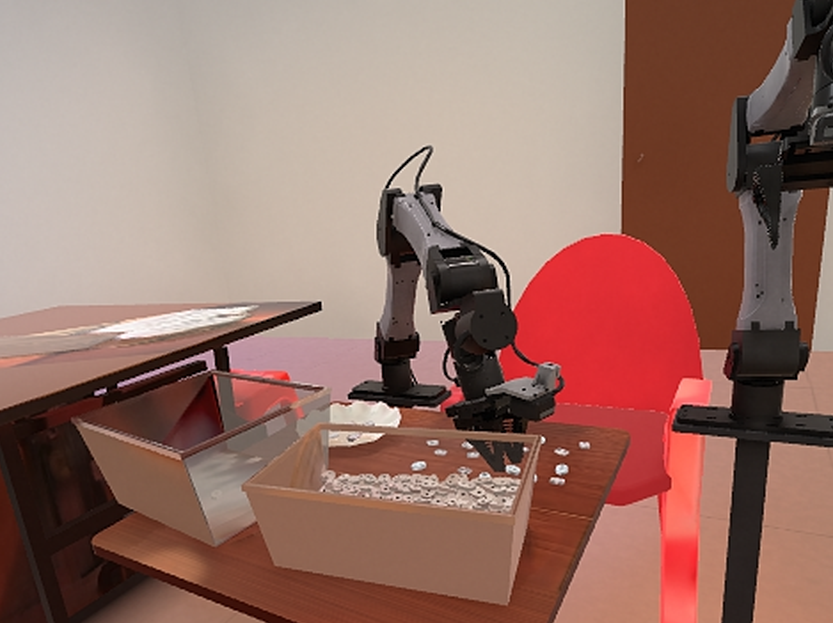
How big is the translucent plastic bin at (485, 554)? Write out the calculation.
Real size: about 29.8 cm
Edge pixels: (254, 475), (527, 521)
Size in the image = sqrt((527 - 254)^2 + (521 - 475)^2) = 277 px
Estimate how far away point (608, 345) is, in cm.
140.9
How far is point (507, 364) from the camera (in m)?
1.50
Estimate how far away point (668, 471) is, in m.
1.03
